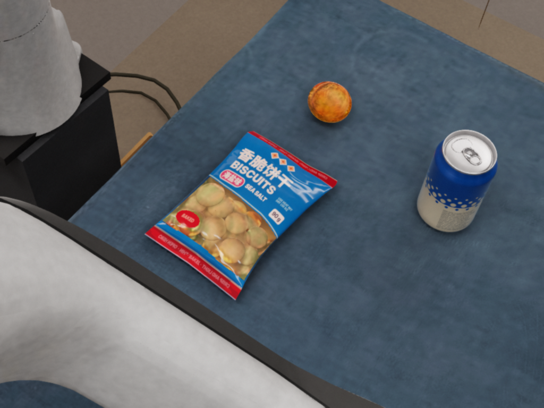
Input: Could you tell me how far apart the point at (x=198, y=334) and the point at (x=24, y=95) really are?
Output: Around 65 cm.
Input: Could you tell me how far apart the point at (x=248, y=367) and the point at (x=18, y=38) really are?
Output: Around 61 cm.
Input: Could you tell me how far apart the point at (x=252, y=166) and the point at (x=103, y=251) really are?
Output: Around 59 cm.
Input: What's the depth of the point at (x=24, y=95) in this frame?
Output: The depth is 90 cm.
Input: Can you tell how far the point at (x=30, y=232) is from the camera?
Output: The point at (x=30, y=232) sits about 29 cm away.
